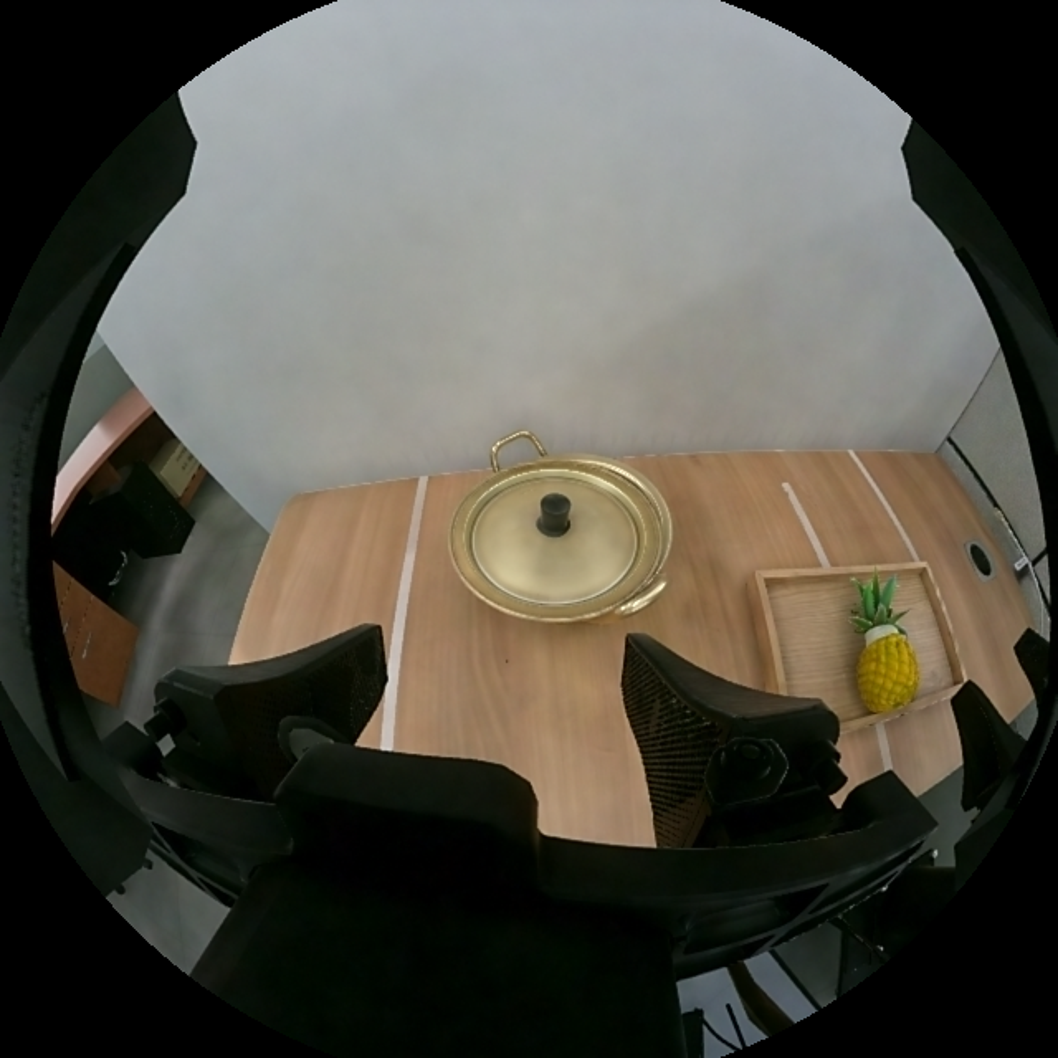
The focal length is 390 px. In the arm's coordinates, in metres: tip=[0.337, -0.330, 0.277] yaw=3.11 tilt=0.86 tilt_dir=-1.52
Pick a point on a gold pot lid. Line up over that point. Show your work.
Gold pot lid: pixel (533, 569)
Where the gripper would land: (546, 735)
Error right in the picture ~ -0.006 m
Error up in the picture ~ 0.107 m
Picture right, in the arm's axes = (cos(yaw), sin(yaw)) = (cos(3.11), sin(3.11)) = (-1.000, 0.032)
Picture up, in the arm's axes = (-sin(yaw), cos(yaw)) = (-0.032, -1.000)
Move = error right * picture right + error up * picture up = -0.006 * (-1.000, 0.032) + 0.107 * (-0.032, -1.000) = (0.003, -0.107) m
Goal = tip + move = (0.337, -0.330) + (0.003, -0.107) = (0.340, -0.437) m
Length of the move = sqrt(0.003**2 + (-0.107)**2) = 0.107 m
Lined up before the move (within 0.02 m)? 0.107 >= 0.02, so no
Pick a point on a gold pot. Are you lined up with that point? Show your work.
Gold pot: pixel (653, 500)
Where the gripper would land: (546, 735)
Error right in the picture ~ 0.094 m
Error up in the picture ~ 0.179 m
Picture right, in the arm's axes = (cos(yaw), sin(yaw)) = (cos(3.11), sin(3.11)) = (-1.000, 0.032)
Picture up, in the arm's axes = (-sin(yaw), cos(yaw)) = (-0.032, -1.000)
Move = error right * picture right + error up * picture up = 0.094 * (-1.000, 0.032) + 0.179 * (-0.032, -1.000) = (-0.100, -0.176) m
Goal = tip + move = (0.337, -0.330) + (-0.100, -0.176) = (0.237, -0.506) m
Length of the move = sqrt((-0.100)**2 + (-0.176)**2) = 0.202 m
Lined up (within 0.02 m)? 0.202 >= 0.02, so no
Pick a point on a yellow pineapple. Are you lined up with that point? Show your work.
Yellow pineapple: pixel (883, 686)
Where the gripper would land: (546, 735)
Error right in the picture ~ 0.274 m
Error up in the picture ~ -0.008 m, ignoring height (the point only appears above the landing spot because of the viewpoint)
Picture right, in the arm's axes = (cos(yaw), sin(yaw)) = (cos(3.11), sin(3.11)) = (-1.000, 0.032)
Picture up, in the arm's axes = (-sin(yaw), cos(yaw)) = (-0.032, -1.000)
Move = error right * picture right + error up * picture up = 0.274 * (-1.000, 0.032) + (-0.008) * (-0.032, -1.000) = (-0.274, 0.017) m
Goal = tip + move = (0.337, -0.330) + (-0.274, 0.017) = (0.063, -0.313) m
Length of the move = sqrt((-0.274)**2 + 0.017**2) = 0.275 m
Lined up (within 0.02 m)? 0.275 >= 0.02, so no
